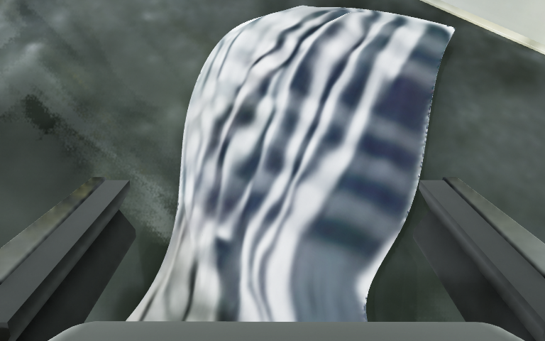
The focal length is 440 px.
Is the gripper to the left of the surface at column 394, row 43 in the image? Answer in JSON.
Answer:
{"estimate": true}
Could you tell me how far to the left or right the surface at column 267, row 77 is from the fingers? In cm, please. Answer in JSON. Use signs: + is right.
Answer:
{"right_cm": -0.3}
What lateral correction lines the TCP up with the surface at column 253, row 96? In cm, please. Answer in JSON. Positive means right.
Answer:
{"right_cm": -0.8}
Given the wrist camera frame, should the end effector be moved up or down to point directly at the surface at column 253, row 96? Answer in JSON.
Answer:
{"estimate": "up"}
How big a vertical shift, in the end effector's frame, aims the gripper at the surface at column 394, row 43? In cm, please. Answer in JSON. Use signs: + is up.
Answer:
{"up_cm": 4.7}
In the gripper frame, how far must I translate up or down so I'm aligned with the surface at column 267, row 77? In cm, please. Answer in JSON. Positive means up.
Answer:
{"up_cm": 3.5}
